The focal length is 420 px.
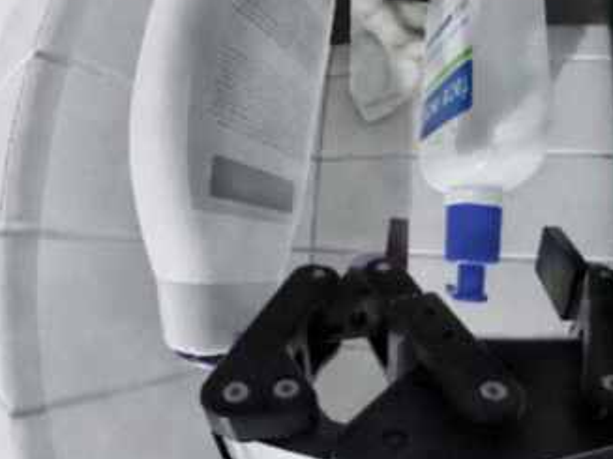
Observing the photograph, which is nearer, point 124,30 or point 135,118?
point 135,118

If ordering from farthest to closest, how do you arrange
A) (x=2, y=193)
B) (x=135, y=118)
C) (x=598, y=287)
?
(x=2, y=193) → (x=135, y=118) → (x=598, y=287)

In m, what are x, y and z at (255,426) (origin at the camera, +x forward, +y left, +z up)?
(0.074, 0.011, -0.037)

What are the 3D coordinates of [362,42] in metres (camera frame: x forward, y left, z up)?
(0.280, -0.035, 0.134)

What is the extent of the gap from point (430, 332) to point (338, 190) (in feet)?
0.837

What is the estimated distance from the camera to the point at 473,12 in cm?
17.9

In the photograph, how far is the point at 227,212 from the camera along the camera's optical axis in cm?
14.4

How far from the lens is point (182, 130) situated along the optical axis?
0.420 ft

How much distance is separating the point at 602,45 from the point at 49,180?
0.345 metres

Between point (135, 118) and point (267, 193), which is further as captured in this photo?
point (267, 193)

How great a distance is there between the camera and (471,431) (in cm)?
6.5

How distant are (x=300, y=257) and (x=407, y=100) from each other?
147 mm

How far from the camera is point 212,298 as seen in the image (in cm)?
14.2

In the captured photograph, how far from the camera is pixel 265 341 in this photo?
92 mm

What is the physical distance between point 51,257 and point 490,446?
0.581 ft

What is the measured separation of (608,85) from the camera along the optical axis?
0.226m

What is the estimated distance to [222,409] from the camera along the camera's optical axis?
74mm
